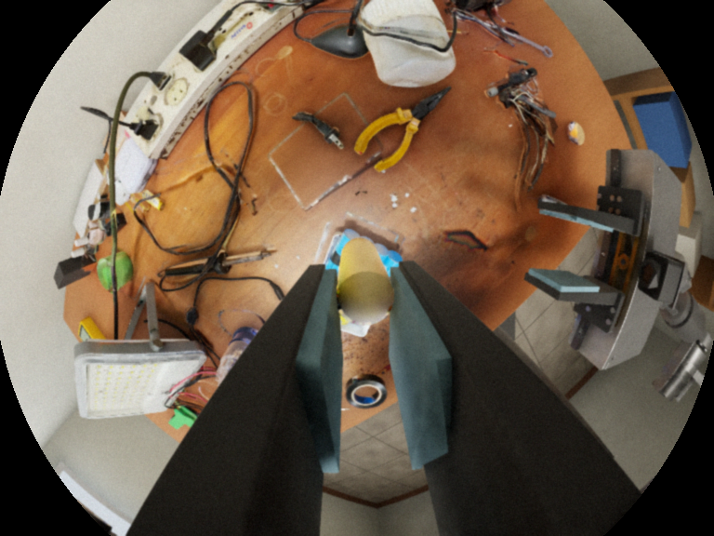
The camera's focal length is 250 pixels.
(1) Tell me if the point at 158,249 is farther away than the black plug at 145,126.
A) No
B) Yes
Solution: B
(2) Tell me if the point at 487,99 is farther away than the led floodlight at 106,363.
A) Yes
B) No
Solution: A
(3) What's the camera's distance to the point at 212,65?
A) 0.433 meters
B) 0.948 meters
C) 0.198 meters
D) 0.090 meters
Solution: C
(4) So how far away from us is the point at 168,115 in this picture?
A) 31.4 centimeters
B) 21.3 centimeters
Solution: B
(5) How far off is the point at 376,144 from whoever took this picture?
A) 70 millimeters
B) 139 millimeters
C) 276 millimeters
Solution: C
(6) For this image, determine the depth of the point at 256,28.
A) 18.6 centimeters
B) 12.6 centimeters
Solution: A
